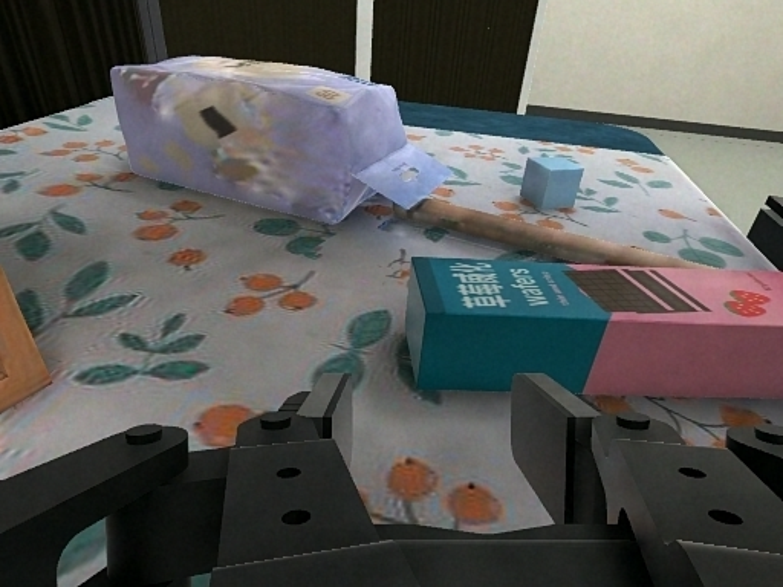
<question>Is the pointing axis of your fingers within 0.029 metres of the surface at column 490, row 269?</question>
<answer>no</answer>
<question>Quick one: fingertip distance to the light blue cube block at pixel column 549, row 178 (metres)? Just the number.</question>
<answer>0.347</answer>
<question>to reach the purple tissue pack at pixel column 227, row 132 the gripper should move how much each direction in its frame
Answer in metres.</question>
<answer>left: 0.133 / up: 0.133 / forward: 0.262</answer>
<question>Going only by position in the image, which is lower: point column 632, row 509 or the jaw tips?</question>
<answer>point column 632, row 509</answer>
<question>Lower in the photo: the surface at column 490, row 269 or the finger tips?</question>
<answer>the finger tips</answer>
